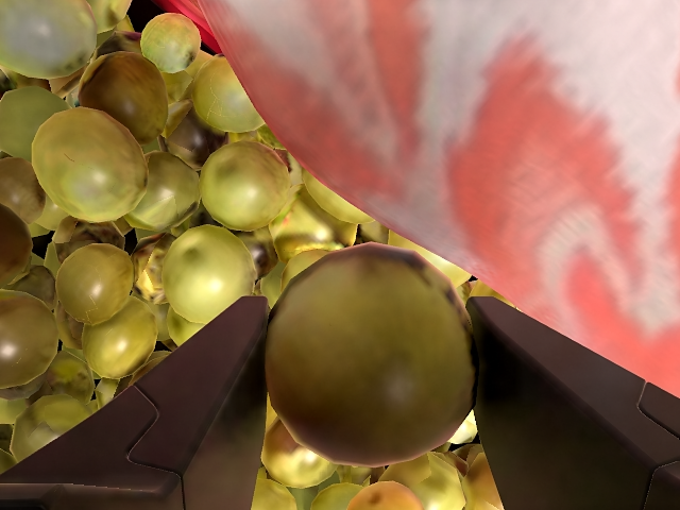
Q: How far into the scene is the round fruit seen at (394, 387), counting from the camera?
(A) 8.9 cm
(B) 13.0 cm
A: A
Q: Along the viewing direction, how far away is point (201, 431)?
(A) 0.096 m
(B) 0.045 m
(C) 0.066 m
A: C
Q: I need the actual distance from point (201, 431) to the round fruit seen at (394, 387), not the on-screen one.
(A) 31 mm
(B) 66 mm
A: A
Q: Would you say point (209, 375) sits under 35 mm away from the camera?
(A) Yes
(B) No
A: B
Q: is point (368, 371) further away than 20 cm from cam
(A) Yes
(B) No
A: B
